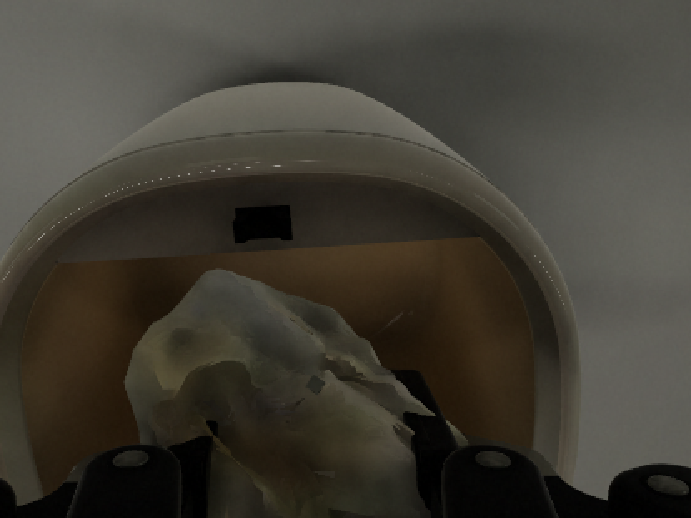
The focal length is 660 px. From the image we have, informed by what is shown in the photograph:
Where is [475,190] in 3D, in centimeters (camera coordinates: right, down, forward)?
(2.4, -1.3, 12.3)

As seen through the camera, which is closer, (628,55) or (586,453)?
(628,55)

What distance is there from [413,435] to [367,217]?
4.9 centimetres

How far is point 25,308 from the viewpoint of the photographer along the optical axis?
0.130m

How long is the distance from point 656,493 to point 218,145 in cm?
8.7

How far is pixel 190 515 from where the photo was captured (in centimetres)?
8.6

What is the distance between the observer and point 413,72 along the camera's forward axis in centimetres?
25.0

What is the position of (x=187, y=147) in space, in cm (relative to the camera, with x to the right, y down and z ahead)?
(-3.0, -2.1, 12.1)

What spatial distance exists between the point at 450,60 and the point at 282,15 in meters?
0.065

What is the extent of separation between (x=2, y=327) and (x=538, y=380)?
11.2 cm

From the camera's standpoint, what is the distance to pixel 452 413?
0.228 m

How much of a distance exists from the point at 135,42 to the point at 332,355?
17.5 centimetres

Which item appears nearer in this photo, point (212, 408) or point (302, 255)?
point (212, 408)

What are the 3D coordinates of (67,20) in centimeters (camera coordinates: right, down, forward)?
(-10.1, -8.6, 23.2)

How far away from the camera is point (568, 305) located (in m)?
0.133

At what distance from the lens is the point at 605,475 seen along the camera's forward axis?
1.072ft

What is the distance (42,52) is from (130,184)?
15.3 centimetres

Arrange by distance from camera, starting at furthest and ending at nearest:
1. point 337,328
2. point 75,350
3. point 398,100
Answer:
1. point 398,100
2. point 75,350
3. point 337,328

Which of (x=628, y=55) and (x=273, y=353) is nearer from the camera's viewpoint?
(x=273, y=353)

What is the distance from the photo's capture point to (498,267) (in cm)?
19.3

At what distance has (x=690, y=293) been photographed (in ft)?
0.967

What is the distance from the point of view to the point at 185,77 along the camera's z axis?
24.3cm

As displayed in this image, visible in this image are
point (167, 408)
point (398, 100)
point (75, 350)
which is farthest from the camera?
point (398, 100)
